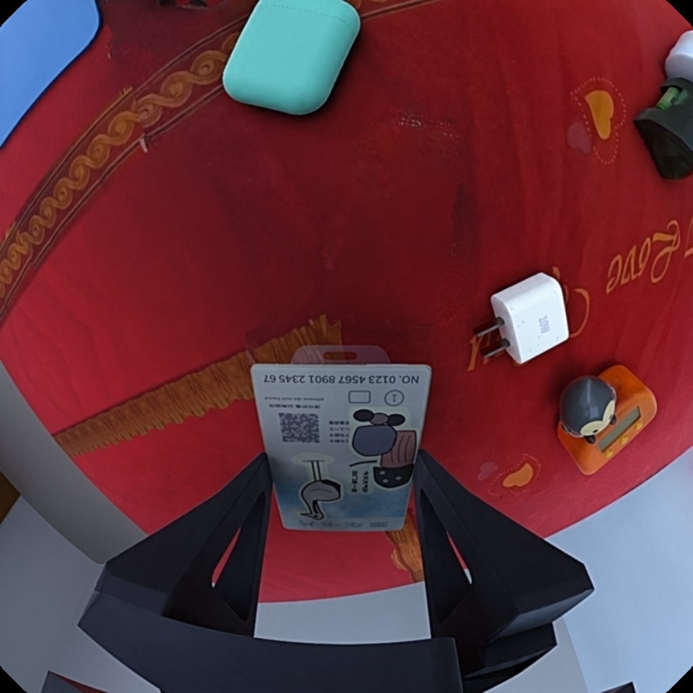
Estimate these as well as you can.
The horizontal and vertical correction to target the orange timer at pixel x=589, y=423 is 123 mm to the right and 0 mm up.
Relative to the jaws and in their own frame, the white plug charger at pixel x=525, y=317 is 82 mm to the right, 46 mm up and 37 mm forward.
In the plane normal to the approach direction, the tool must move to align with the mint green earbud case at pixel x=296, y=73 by 16 mm to the left and 141 mm up.
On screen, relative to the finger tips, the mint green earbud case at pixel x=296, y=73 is higher.
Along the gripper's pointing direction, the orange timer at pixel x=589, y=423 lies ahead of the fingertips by 13 mm.
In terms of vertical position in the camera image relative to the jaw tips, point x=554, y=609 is further down.
